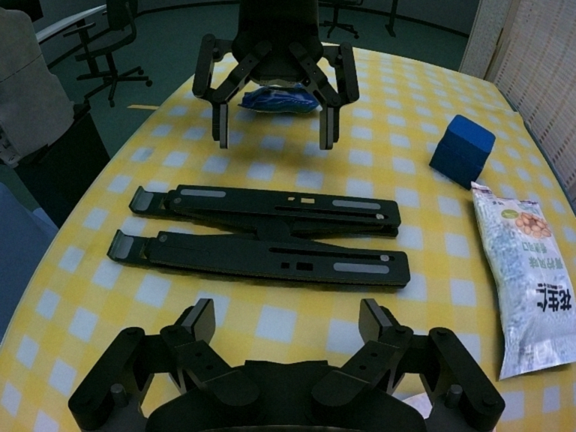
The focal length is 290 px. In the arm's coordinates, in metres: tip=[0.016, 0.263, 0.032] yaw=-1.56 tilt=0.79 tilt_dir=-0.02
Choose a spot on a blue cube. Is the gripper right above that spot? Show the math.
Blue cube: pixel (457, 145)
Spot straight below the gripper: (285, 333)
Offset right in the picture ≈ 0.197 m
Offset up in the picture ≈ 0.181 m
Picture right, in the arm's axes = (cos(yaw), sin(yaw)) = (cos(-1.56), sin(-1.56)) = (0.011, -1.000)
Picture up, in the arm's axes = (-sin(yaw), cos(yaw)) = (1.000, 0.011)
Move = offset right × picture right + offset up × picture up = 0.197 × (0.011, -1.000) + 0.181 × (1.000, 0.011) = (0.183, -0.195) m
Goal = tip + move = (0.016, 0.263) + (0.183, -0.195) = (0.199, 0.068) m
Distance to move = √(0.183² + (-0.195)²) = 0.267 m
Lined up (within 0.02 m)? 0.267 ≥ 0.02, so no
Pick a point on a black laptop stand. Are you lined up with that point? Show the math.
Black laptop stand: pixel (320, 265)
Spot straight below the gripper: (285, 333)
Offset right in the picture ≈ 0.028 m
Offset up in the picture ≈ 0.048 m
Picture right, in the arm's axes = (cos(yaw), sin(yaw)) = (cos(-1.56), sin(-1.56)) = (0.011, -1.000)
Picture up, in the arm's axes = (-sin(yaw), cos(yaw)) = (1.000, 0.011)
Move = offset right × picture right + offset up × picture up = 0.028 × (0.011, -1.000) + 0.048 × (1.000, 0.011) = (0.048, -0.027) m
Goal = tip + move = (0.016, 0.263) + (0.048, -0.027) = (0.064, 0.236) m
Distance to move = √(0.048² + (-0.027)²) = 0.055 m
Lined up (within 0.02 m)? 0.055 ≥ 0.02, so no
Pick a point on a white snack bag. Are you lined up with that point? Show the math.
White snack bag: pixel (505, 239)
Spot straight below the gripper: (285, 333)
Offset right in the picture ≈ 0.213 m
Offset up in the picture ≈ 0.061 m
Picture right, in the arm's axes = (cos(yaw), sin(yaw)) = (cos(-1.56), sin(-1.56)) = (0.011, -1.000)
Picture up, in the arm's axes = (-sin(yaw), cos(yaw)) = (1.000, 0.011)
Move = offset right × picture right + offset up × picture up = 0.213 × (0.011, -1.000) + 0.061 × (1.000, 0.011) = (0.063, -0.212) m
Goal = tip + move = (0.016, 0.263) + (0.063, -0.212) = (0.079, 0.051) m
Distance to move = √(0.063² + (-0.212)²) = 0.221 m
Lined up (within 0.02 m)? 0.221 ≥ 0.02, so no
